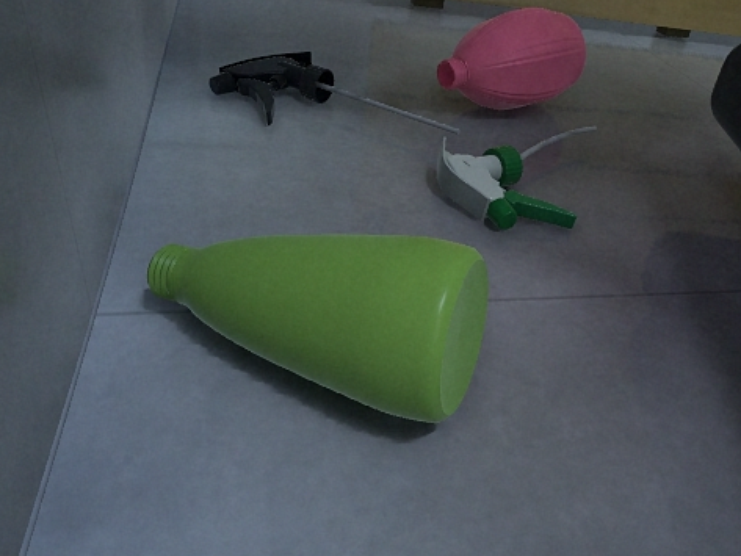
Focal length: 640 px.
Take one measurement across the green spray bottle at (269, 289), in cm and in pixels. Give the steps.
Real size ≈ 14.7 cm
Opposite edges: (150, 260), (480, 342)
Apparent size = √((480 − 150)² + (342 − 260)²) = 340 px
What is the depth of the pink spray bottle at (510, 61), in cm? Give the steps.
Real size ≈ 7.8 cm
Opposite edges: (499, 14), (522, 106)
Apparent size = √((522 − 499)² + (106 − 14)²) = 95 px
Depth = focal length × real size ÷ apparent size = 640 × 7.8 ÷ 95 = 52.5 cm
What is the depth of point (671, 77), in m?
0.775
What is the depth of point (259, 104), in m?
0.491
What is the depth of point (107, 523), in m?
0.207
